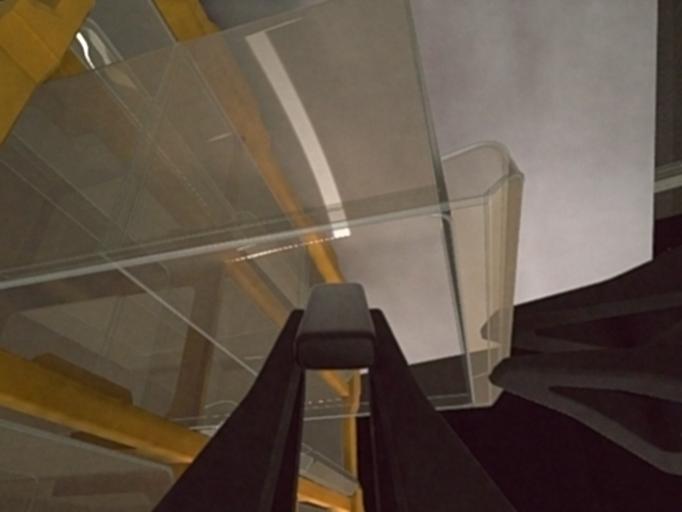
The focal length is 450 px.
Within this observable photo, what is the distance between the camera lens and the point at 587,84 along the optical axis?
28.4cm

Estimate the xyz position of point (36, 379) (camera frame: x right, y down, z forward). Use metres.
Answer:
(-0.079, 0.032, 0.117)

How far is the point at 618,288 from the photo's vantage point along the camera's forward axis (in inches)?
4.97

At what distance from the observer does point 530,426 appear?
1355 millimetres

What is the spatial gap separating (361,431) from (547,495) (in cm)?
58.4

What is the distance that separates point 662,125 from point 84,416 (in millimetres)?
1399

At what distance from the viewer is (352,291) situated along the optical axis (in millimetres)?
139

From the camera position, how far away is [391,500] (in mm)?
104

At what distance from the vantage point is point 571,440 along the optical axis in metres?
1.243

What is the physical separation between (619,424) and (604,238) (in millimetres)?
332

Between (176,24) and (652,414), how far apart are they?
0.260 meters

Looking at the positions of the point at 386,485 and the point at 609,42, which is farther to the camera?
the point at 609,42

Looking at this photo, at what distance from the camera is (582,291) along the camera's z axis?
12.9 centimetres

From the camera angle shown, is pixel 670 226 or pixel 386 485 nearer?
pixel 386 485

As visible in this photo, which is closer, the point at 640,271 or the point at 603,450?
the point at 640,271

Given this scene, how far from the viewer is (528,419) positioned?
1.366 metres

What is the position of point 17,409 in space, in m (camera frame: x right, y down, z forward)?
(-0.083, 0.039, 0.116)
